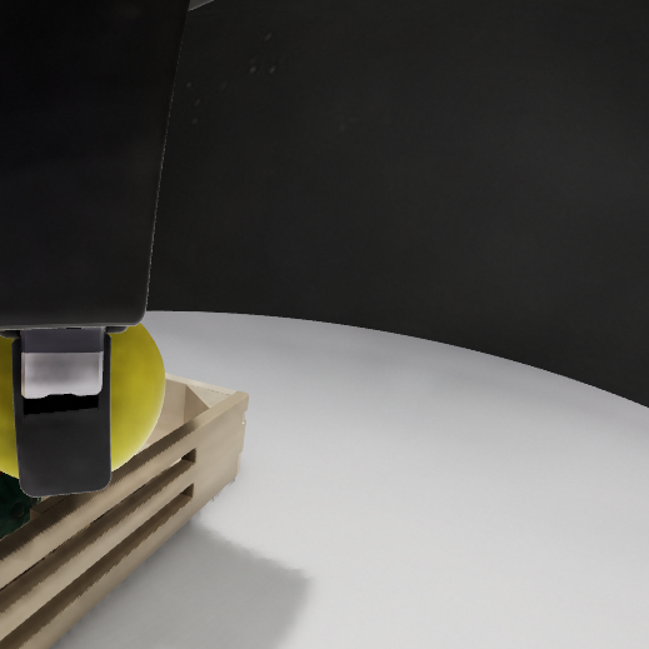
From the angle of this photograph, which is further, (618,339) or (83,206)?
(618,339)

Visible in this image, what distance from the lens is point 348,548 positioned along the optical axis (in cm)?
27.4

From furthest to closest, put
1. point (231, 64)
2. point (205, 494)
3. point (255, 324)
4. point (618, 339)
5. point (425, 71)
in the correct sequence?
1. point (231, 64)
2. point (425, 71)
3. point (618, 339)
4. point (255, 324)
5. point (205, 494)

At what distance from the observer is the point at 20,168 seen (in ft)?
0.22

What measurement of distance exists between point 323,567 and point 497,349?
746 mm

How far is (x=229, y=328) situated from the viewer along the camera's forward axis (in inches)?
28.44

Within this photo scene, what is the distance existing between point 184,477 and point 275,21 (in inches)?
39.98

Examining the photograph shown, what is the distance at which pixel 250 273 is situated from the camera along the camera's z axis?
3.620 ft

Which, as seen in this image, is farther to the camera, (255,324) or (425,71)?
(425,71)

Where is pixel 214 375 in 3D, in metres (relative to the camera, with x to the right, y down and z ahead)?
(-0.105, 0.048, 0.521)

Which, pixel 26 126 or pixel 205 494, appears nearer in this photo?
pixel 26 126

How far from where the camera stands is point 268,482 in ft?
1.09

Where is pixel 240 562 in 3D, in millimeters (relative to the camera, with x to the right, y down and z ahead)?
(-40, 113, 248)

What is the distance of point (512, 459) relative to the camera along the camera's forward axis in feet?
1.39

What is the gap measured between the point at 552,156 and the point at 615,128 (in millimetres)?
124

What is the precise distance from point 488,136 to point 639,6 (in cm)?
37.6

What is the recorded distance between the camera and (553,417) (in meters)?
0.56

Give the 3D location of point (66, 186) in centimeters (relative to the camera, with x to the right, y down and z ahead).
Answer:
(-3.6, -2.0, 7.2)

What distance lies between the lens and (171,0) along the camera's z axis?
0.07m

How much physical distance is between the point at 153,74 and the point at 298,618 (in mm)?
215

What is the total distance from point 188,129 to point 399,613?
1096 millimetres

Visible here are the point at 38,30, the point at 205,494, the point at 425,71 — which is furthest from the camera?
the point at 425,71

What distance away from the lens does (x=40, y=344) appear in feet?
0.30
